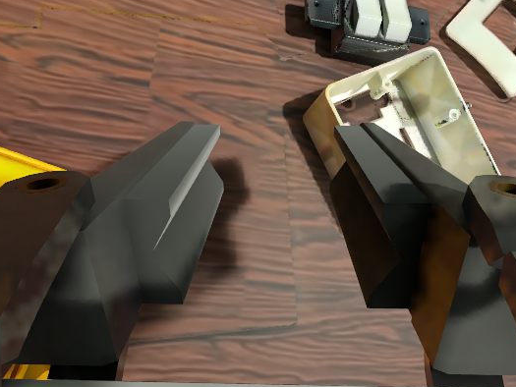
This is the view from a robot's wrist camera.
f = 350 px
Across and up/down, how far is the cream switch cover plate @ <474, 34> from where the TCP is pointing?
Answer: 4.7 inches to the right, 1.4 inches up
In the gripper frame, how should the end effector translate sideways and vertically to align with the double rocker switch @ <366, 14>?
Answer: 1.7 inches to the right, 1.8 inches up
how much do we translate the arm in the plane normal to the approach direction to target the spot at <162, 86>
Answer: 2.3 inches to the left, 0.4 inches up
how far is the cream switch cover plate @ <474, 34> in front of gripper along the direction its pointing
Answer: 5.3 inches
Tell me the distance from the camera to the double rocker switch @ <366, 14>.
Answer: 6.8 inches
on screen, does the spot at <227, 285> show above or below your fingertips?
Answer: below
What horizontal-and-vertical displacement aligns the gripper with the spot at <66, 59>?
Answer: 4.1 inches to the left, 1.0 inches up
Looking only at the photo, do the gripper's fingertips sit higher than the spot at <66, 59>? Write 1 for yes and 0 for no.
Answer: 0
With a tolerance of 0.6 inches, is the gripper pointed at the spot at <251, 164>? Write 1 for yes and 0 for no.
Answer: 0
